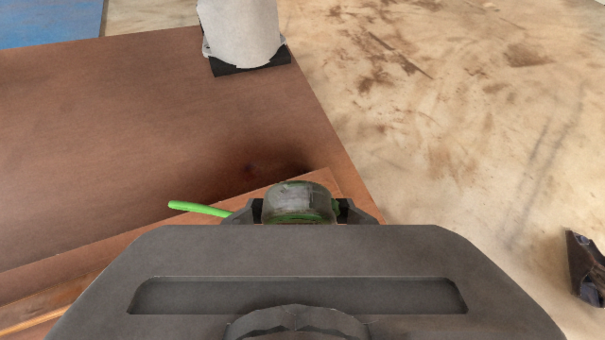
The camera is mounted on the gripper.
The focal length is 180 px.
**Given 0.13 metres, is the metal hand plane at [590, 290] nearer the camera than that?**
no

**camera to the surface at [474, 158] longer than camera to the surface at [210, 112]?**
yes

**Find the distance between the surface at [210, 112] and the metal hand plane at [590, 290]. Use meters. No need to be exact.**
0.77

**Depth of the surface at [459, 50] from the viewer, in meters? No need to be exact.**
0.65

**Which one is more in the foreground, the surface at [563, 322] or the surface at [525, 98]?**
surface at [563, 322]

**Depth estimate for the surface at [524, 269], please. Use meters. No need to be exact.**
0.34

